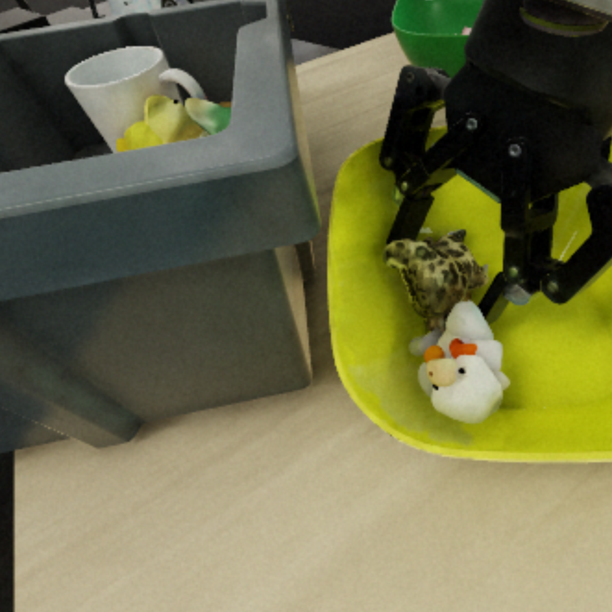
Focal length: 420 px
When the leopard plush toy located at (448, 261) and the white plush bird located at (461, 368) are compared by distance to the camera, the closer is the white plush bird.
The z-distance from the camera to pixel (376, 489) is 21.4 cm.
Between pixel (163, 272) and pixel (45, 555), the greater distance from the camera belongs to pixel (45, 555).
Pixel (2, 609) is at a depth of 110.5 cm.
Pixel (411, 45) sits 34.6 cm from the camera.
